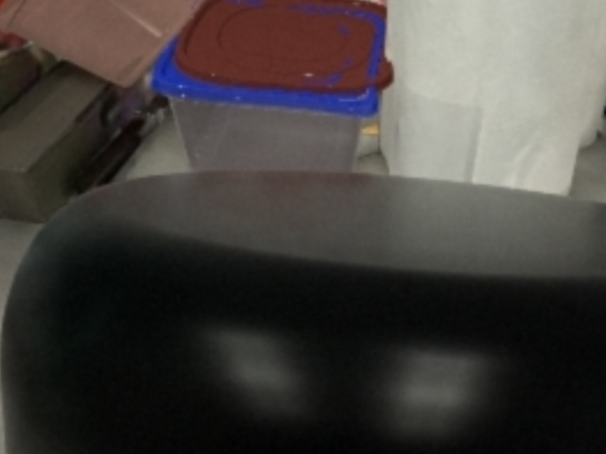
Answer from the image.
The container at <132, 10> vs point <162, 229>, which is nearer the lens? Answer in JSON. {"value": "point <162, 229>"}
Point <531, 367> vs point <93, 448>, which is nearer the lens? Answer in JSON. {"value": "point <531, 367>"}
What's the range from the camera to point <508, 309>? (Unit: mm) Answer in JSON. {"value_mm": 124}
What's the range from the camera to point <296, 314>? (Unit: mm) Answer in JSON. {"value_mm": 128}
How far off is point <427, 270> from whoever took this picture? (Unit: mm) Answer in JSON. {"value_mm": 134}
